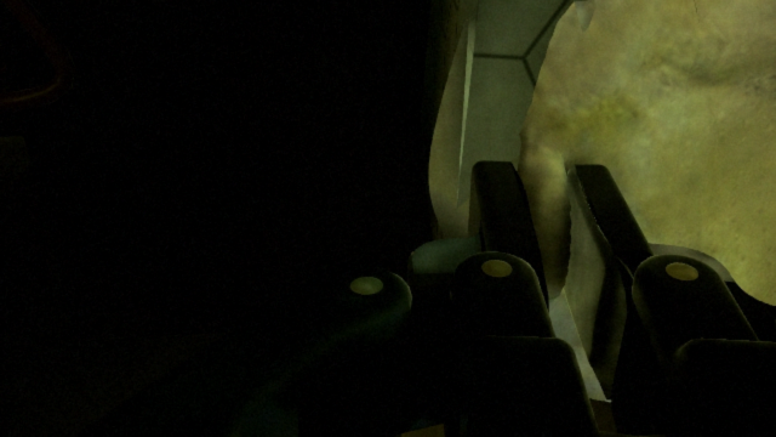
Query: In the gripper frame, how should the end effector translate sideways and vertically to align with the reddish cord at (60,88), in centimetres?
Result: Left by 14.7 cm, down by 3.1 cm.
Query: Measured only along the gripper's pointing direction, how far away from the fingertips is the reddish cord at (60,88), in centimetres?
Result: Roughly 15.8 cm.
